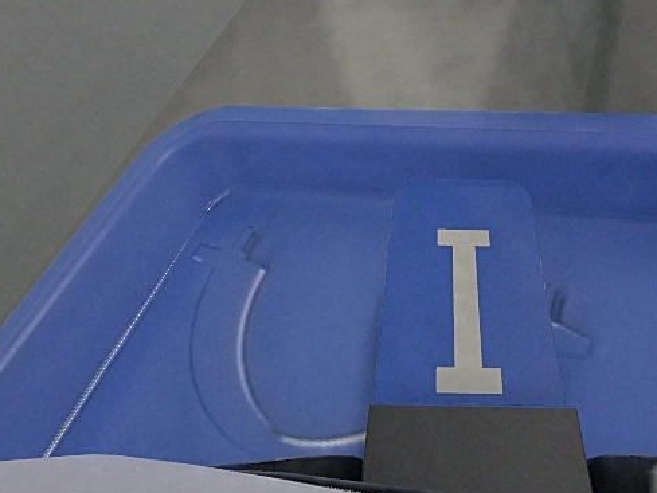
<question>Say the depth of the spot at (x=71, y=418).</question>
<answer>231 mm</answer>
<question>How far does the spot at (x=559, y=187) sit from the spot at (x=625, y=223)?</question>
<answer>25 mm</answer>
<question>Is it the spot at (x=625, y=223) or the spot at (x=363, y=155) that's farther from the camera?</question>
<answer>the spot at (x=363, y=155)</answer>
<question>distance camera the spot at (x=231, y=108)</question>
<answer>256 mm</answer>
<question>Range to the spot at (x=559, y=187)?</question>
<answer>189 mm</answer>
